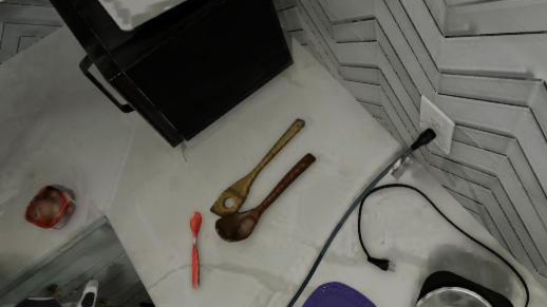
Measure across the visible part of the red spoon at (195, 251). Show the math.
Actual size ≈ 16.9 cm
Edge pixels: (195, 212), (195, 289)
Size in the image = 289 - 212 = 77 px
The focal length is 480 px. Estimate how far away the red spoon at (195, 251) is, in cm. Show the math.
Distance from the camera = focal length · actual size / size in the image = 480 · 16.9 / 77 = 105.4 cm
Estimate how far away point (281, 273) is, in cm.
100.4
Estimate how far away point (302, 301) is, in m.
0.973
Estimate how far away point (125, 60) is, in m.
0.907
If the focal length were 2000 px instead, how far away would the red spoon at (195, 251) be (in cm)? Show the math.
Distance from the camera = focal length · actual size / size in the image = 2000 · 16.9 / 77 = 439.0 cm
